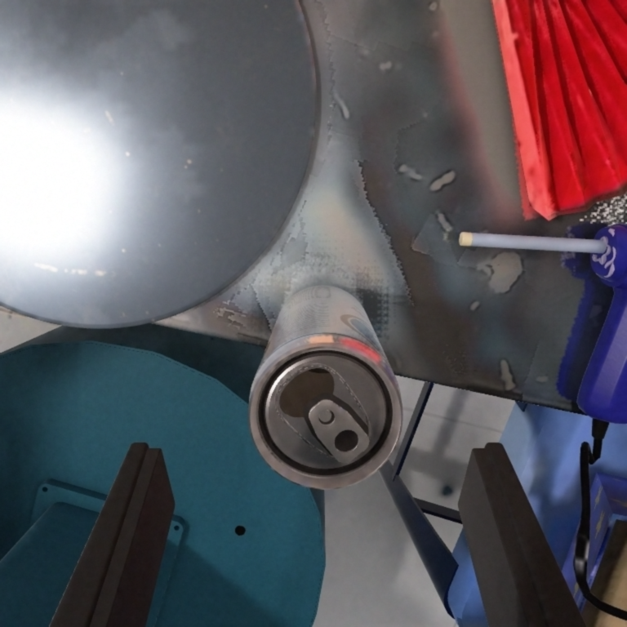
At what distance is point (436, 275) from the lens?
0.978ft

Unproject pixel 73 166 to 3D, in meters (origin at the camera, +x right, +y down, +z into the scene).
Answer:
(-0.130, -0.079, 0.284)

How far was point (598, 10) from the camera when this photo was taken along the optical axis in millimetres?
260

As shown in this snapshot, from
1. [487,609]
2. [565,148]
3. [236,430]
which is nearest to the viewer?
[487,609]

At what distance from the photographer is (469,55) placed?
0.905 feet

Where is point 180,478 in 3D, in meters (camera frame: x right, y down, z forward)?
(-0.158, 0.196, 0.627)

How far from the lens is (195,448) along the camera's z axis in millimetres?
619

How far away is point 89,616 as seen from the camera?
9.1 centimetres

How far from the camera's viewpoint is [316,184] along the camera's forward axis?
289 mm

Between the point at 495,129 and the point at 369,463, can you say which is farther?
the point at 495,129

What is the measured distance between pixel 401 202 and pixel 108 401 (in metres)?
0.459

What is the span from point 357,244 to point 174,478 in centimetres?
45.0

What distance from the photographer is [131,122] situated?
0.917 feet

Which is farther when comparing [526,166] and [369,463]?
[526,166]

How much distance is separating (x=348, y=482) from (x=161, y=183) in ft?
0.631

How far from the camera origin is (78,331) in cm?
65.7

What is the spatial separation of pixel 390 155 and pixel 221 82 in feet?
0.319
